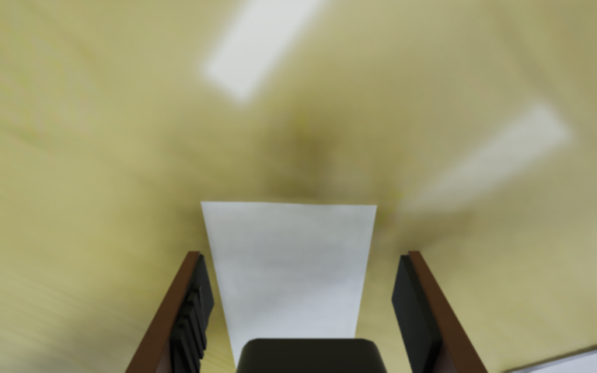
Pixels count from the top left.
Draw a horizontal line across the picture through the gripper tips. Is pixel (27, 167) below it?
No
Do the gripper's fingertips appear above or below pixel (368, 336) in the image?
Above
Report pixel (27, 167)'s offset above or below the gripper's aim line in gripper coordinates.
Up: 0.038 meters
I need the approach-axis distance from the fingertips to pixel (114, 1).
0.015 meters
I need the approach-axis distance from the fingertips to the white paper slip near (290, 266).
0.019 meters
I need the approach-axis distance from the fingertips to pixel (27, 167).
0.021 meters
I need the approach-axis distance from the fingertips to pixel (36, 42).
0.017 meters
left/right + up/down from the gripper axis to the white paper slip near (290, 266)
Left: 0.006 meters, then down: 0.013 meters
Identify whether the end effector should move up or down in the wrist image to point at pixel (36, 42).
Up
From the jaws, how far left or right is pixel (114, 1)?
Left: 0.054 meters
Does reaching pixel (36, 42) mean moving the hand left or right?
Left
